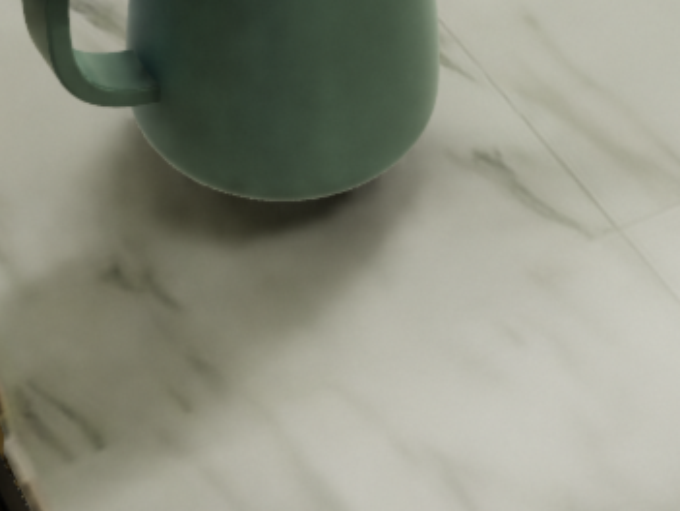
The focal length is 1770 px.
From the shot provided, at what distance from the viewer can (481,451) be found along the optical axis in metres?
0.704

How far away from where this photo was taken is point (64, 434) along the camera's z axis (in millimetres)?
705

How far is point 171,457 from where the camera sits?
0.699 meters

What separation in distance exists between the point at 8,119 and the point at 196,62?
0.148 meters

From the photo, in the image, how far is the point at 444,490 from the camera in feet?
2.272

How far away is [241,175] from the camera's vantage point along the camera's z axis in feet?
2.413

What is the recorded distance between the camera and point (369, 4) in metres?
0.688

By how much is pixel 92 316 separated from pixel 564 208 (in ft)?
0.700

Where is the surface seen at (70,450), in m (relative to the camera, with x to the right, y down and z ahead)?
(-0.106, 0.076, 0.701)

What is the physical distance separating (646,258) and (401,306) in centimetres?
11.0

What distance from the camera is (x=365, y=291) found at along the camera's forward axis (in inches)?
29.71

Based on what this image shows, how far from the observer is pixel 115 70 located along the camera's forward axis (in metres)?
0.725

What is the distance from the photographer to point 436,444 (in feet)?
2.316

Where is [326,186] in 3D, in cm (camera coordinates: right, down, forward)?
(-0.6, -2.9, 74.3)

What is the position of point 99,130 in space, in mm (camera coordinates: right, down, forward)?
(-110, -57, 812)
